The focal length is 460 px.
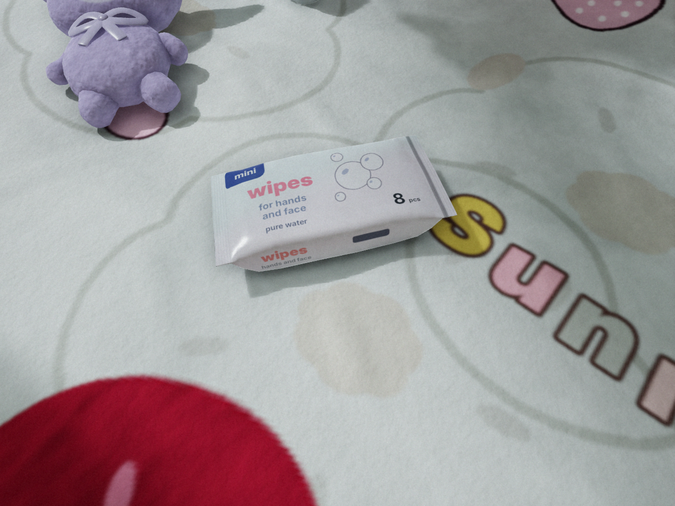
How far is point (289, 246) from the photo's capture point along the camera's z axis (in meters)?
0.166

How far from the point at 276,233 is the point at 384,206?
0.041 meters

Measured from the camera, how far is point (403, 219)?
0.552ft

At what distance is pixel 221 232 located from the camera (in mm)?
172

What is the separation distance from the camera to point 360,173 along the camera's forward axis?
0.180 m

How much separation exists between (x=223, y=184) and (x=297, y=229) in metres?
0.043

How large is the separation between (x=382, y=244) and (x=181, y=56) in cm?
15.2

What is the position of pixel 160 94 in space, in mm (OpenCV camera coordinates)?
(-85, -76, 220)

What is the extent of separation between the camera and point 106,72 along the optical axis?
21.7 centimetres

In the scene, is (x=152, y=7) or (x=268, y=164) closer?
(x=268, y=164)

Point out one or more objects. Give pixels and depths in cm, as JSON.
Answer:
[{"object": "purple plush toy", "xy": [113, 65], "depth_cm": 21.7}, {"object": "small white wipes pack", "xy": [317, 191], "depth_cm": 17.6}]

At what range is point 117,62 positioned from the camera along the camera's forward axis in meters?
0.218

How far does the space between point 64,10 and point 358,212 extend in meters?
0.200

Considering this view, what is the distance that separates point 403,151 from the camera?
188 mm

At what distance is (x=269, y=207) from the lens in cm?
17.2

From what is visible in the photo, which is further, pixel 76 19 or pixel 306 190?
pixel 76 19

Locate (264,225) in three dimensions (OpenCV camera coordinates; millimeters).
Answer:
(-27, -10, 168)
